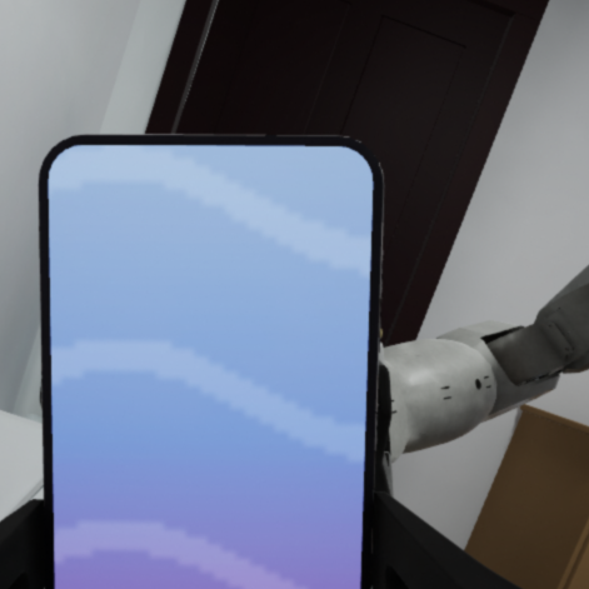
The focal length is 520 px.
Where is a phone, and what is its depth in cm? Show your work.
Position in the image: (219, 275)
Edges: (42, 425), (377, 425)
Span in the image = 377 − 42 = 335 px
Real span ≈ 6.8 cm
Distance = focal length × real span ÷ span in the image = 520 × 6.8 ÷ 335 = 10.6 cm
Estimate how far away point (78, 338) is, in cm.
10.4
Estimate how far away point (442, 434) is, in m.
0.461
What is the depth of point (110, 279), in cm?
10.3
